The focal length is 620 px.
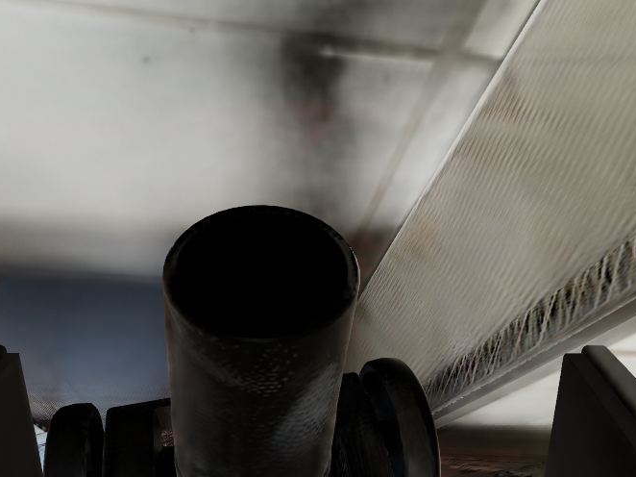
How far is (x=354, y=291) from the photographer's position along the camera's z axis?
11.2 cm

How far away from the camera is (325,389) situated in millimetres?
120

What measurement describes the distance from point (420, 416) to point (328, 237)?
94 millimetres

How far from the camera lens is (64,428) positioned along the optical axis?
0.598 feet

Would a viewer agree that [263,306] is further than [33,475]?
Yes

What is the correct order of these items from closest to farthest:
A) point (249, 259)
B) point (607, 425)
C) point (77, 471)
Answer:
1. point (607, 425)
2. point (249, 259)
3. point (77, 471)

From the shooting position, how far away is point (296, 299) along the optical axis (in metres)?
0.139

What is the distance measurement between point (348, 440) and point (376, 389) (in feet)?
0.138

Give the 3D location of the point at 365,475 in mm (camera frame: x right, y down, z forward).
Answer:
(14, 69, 182)

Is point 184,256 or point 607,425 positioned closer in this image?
point 607,425

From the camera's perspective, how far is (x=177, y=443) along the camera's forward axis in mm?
139

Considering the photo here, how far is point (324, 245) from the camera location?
125 mm

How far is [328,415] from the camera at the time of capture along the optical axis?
0.424 ft

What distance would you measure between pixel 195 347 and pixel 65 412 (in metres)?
0.104

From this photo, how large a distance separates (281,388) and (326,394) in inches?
0.53

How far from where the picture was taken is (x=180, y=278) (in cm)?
11.9

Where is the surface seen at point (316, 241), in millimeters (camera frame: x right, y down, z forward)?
(0, 1, 126)

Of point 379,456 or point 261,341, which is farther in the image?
point 379,456

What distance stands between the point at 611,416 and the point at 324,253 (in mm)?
60

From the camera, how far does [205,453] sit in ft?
0.423

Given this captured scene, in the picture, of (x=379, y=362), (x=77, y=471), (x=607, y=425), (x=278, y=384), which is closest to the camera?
(x=607, y=425)

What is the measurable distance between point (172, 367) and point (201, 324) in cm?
2.2

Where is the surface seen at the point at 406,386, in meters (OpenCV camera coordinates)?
(0.028, 0.047, 0.199)
